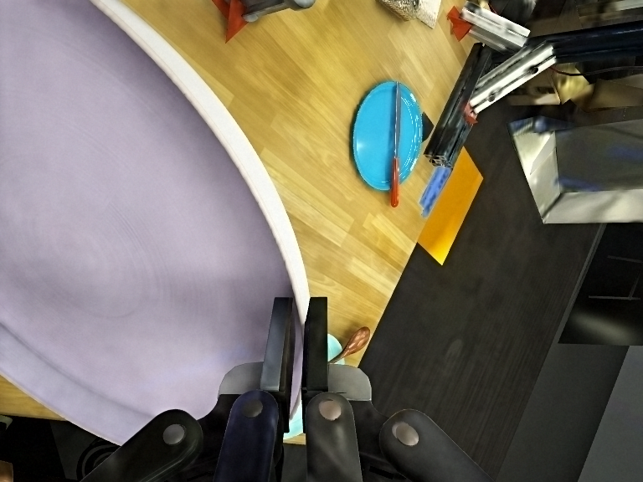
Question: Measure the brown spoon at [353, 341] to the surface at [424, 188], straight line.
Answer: The segment joining the brown spoon at [353, 341] and the surface at [424, 188] has a length of 0.325 meters.

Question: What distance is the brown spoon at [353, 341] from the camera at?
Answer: Seen from the camera, the brown spoon at [353, 341] lies at a depth of 0.695 meters.

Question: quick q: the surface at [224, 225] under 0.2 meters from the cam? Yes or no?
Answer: yes

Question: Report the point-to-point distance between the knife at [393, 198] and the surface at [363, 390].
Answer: The real-world distance between the knife at [393, 198] and the surface at [363, 390] is approximately 0.606 meters.

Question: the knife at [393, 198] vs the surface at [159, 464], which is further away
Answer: Of the knife at [393, 198] and the surface at [159, 464], the one with the larger depth is the knife at [393, 198].

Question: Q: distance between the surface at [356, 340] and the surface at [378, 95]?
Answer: Measured point to point, the surface at [356, 340] and the surface at [378, 95] are 0.412 meters apart.

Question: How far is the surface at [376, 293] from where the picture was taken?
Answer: The z-distance from the camera to the surface at [376, 293] is 0.757 meters.

